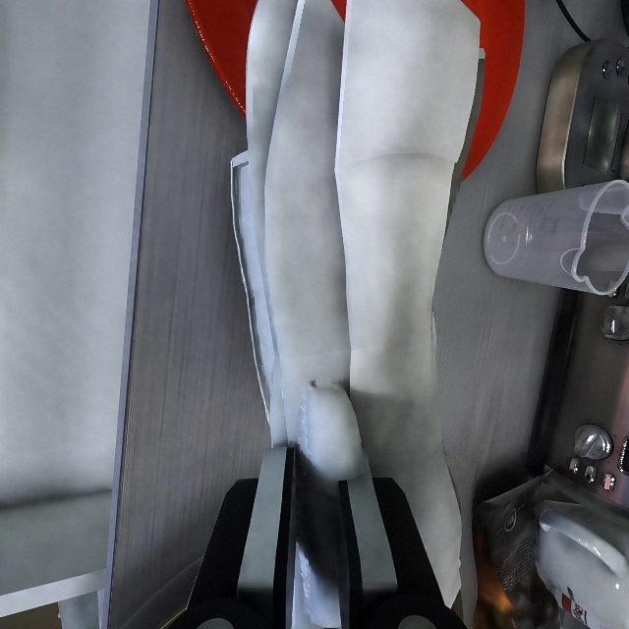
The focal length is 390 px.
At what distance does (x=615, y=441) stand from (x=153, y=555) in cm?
39.9

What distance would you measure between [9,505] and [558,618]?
575 millimetres

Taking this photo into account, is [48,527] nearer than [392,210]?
No

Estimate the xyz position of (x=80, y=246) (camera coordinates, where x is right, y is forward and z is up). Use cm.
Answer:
(-20.8, 34.7, 6.0)

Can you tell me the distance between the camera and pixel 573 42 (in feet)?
1.197

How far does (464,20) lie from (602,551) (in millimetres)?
477

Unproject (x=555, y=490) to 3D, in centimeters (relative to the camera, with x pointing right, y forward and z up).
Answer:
(30.6, 49.8, -22.4)

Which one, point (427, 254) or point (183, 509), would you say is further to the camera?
point (183, 509)

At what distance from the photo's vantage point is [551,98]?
0.351 meters

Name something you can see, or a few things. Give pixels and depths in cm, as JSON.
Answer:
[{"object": "dark food bag", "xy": [503, 590], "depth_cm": 40.9}, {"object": "clear plastic cup", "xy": [565, 225], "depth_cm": 27.5}]

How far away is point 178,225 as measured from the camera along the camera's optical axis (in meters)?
0.214

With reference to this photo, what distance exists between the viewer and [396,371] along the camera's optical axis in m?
0.085

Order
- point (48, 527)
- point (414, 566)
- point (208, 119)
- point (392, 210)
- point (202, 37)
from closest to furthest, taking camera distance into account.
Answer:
point (414, 566) < point (392, 210) < point (202, 37) < point (208, 119) < point (48, 527)

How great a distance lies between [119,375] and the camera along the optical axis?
0.381 meters

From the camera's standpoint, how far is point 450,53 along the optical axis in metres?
0.073

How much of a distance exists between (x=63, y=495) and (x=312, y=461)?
405 mm

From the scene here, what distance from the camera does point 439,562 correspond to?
0.094 m

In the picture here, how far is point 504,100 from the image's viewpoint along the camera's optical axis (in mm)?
296
